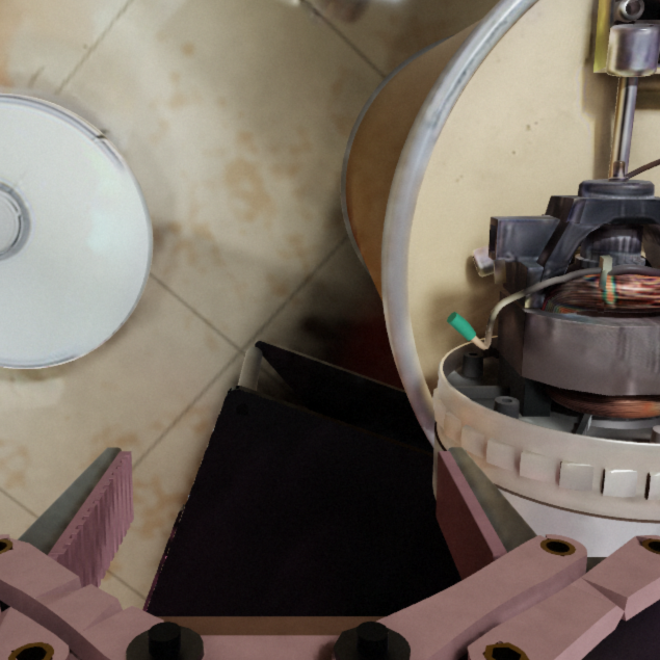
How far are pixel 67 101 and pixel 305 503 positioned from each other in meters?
0.597

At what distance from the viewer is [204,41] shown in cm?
89.0

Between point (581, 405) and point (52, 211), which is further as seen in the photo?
point (52, 211)

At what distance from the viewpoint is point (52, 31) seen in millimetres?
879

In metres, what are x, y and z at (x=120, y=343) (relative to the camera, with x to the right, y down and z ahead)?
(-0.297, 0.019, 0.997)

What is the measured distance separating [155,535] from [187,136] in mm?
593

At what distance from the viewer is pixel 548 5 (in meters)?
0.355

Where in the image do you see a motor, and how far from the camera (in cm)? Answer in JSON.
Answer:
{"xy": [582, 396], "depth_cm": 30.0}

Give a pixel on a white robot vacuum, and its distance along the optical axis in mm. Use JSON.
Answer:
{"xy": [71, 230], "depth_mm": 870}

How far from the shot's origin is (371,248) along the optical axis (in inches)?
23.06

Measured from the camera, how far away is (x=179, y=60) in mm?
895

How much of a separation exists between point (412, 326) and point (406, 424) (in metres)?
0.496

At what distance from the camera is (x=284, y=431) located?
693mm

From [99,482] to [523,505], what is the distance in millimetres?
180

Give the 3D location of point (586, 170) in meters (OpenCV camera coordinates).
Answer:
(0.135, -0.084, 0.379)

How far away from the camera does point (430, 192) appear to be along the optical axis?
379 mm

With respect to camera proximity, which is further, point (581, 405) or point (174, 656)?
point (581, 405)

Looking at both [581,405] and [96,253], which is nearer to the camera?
[581,405]

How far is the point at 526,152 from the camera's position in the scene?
1.230ft
